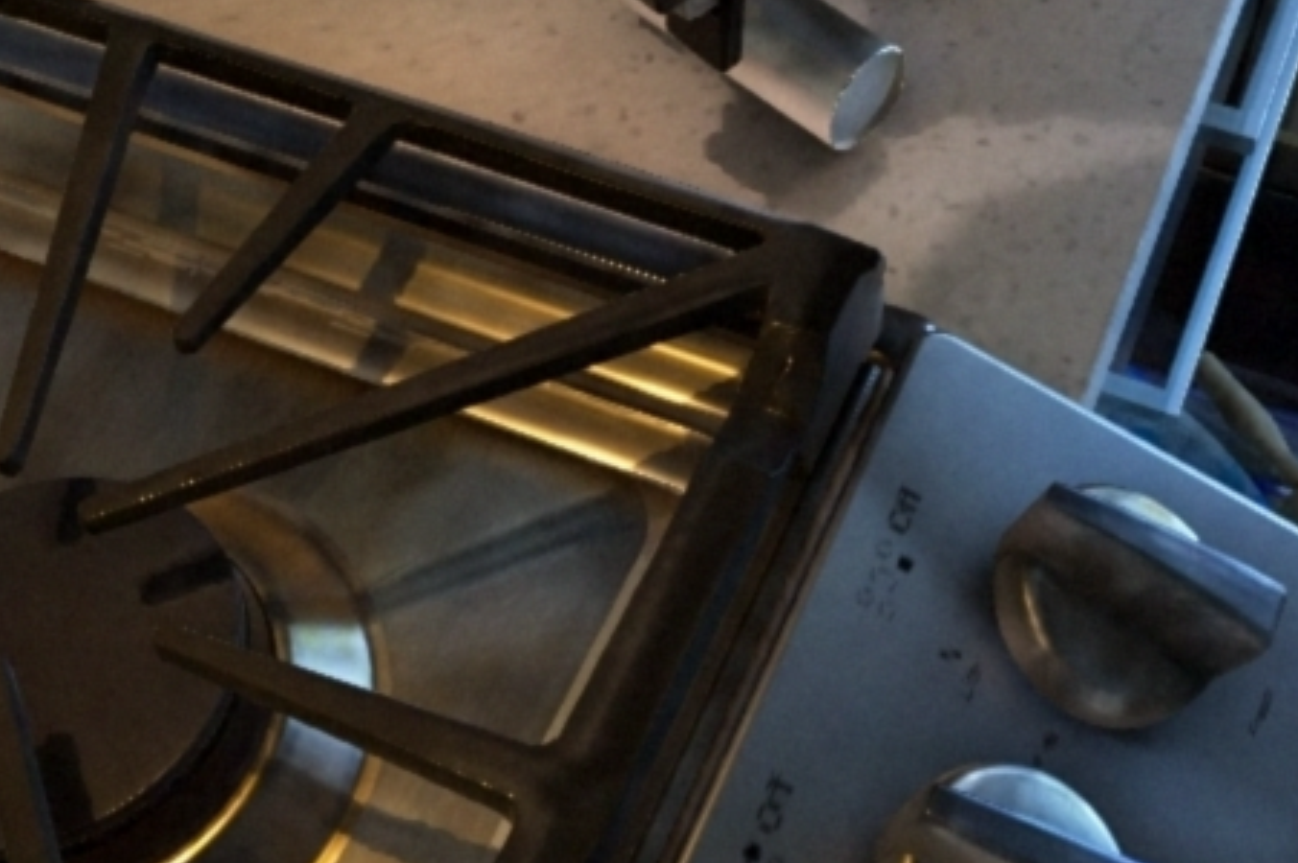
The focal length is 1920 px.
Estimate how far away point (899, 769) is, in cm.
38.2
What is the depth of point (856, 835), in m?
0.373
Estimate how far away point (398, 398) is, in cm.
41.2
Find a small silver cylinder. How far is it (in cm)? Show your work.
Position in the image: (798, 61)
Opposite edges: (774, 106), (837, 9)
Apparent span = √((837 - 774)² + (106 - 9)²) = 116 px
Real span ≈ 3.0 cm
Distance = focal length · real span / apparent span = 1920 · 3.0 / 116 = 49.7 cm
